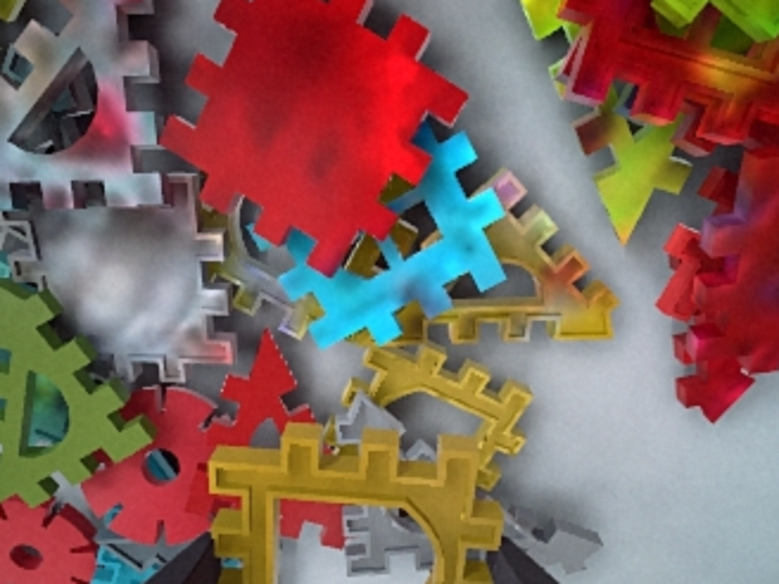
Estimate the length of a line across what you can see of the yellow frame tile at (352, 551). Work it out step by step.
Real size ≈ 5.1 cm
Edge pixels: (213, 541), (486, 562)
Size in pixels = √((486 − 213)² + (562 − 541)²) = 274 px
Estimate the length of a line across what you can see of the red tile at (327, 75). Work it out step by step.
Real size ≈ 4.6 cm
Edge pixels: (252, 201), (372, 3)
Size in pixels = √((372 − 252)² + (201 − 3)²) = 232 px
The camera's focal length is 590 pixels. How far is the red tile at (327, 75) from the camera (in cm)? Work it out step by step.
Distance = focal length × real size / size in pixels = 590 × 4.6 / 232 = 11.7 cm
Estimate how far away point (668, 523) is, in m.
0.18
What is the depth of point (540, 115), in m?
0.14
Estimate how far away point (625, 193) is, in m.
0.13
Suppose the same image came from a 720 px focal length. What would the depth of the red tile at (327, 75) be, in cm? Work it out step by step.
Distance = focal length × real size / size in pixels = 720 × 4.6 / 232 = 14.3 cm
